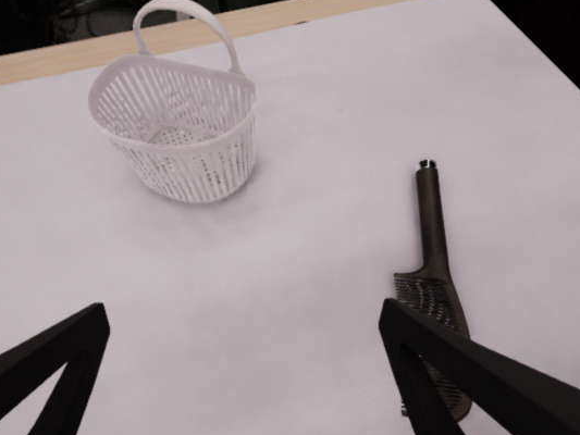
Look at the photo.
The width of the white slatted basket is 12cm.
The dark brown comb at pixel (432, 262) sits 25cm from the camera.
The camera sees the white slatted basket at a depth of 22cm.
